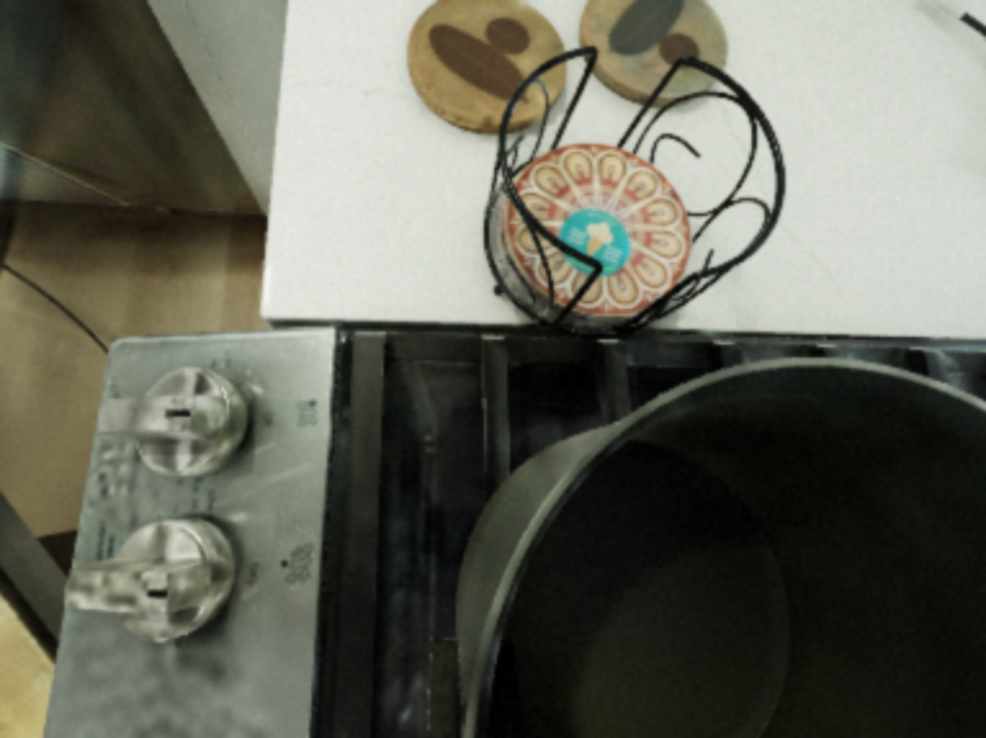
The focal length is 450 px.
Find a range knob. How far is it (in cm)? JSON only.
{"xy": [196, 585], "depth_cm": 18.7}
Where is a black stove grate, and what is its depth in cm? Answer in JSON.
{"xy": [606, 358], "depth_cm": 22.1}
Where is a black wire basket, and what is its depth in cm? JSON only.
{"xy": [758, 243], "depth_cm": 17.9}
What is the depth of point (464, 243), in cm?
25.8
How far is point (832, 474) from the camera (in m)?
0.153
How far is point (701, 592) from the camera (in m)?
0.197
